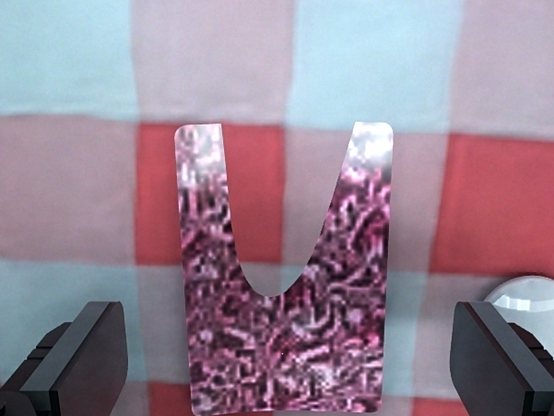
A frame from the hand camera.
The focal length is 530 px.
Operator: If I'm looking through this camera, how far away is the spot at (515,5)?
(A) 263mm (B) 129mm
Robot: (B) 129mm
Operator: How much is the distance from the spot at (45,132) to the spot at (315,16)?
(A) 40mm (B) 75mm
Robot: (B) 75mm
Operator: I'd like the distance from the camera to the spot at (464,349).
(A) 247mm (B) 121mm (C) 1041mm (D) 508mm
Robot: (B) 121mm
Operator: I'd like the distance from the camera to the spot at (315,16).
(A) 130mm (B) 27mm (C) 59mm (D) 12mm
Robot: (A) 130mm
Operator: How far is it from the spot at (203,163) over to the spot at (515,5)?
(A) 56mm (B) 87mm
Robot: (B) 87mm
